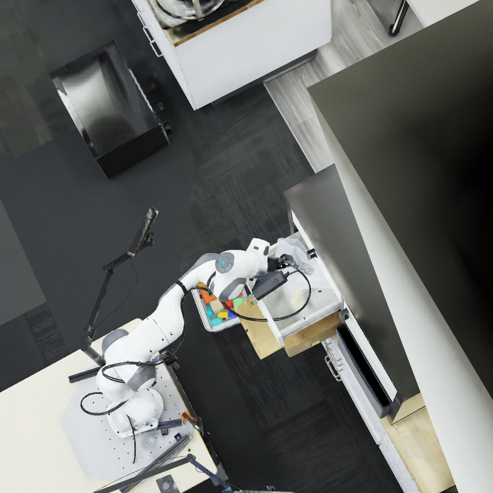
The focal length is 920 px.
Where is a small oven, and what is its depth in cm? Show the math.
Position in the image: (101, 124)
Edge pixels: (81, 56), (142, 159)
Apparent size = sqrt((142 - 81)^2 + (159 - 56)^2) = 120 px
Physical size ≈ 60.3 cm
Depth = focal length * physical size / apparent size = 920 * 60.3 / 120 = 462.3 cm
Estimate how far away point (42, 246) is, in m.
4.74
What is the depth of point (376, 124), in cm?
174.1
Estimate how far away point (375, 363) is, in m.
3.01
